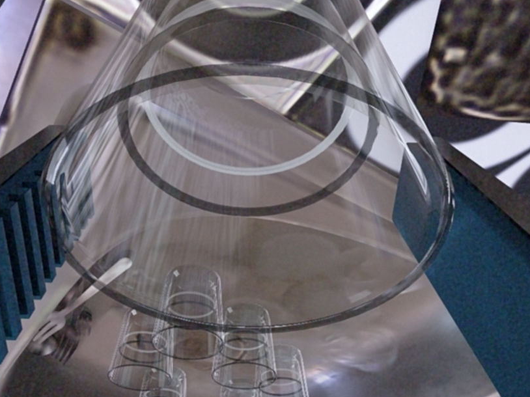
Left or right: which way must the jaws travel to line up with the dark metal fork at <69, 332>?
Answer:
That's left.
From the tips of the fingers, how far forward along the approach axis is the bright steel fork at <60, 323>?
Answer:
11.0in ahead.
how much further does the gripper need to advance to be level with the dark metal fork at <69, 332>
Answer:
It's 11.6in.
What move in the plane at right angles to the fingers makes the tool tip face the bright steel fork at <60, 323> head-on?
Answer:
That's 6.7in left and 10.6in down.
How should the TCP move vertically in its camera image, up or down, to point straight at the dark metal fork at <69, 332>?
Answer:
Down, in the image.
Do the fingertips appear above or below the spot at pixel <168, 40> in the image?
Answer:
In the image, the fingertips are below the spot at pixel <168, 40>.
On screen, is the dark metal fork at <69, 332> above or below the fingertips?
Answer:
In the image, the dark metal fork at <69, 332> is below the fingertips.
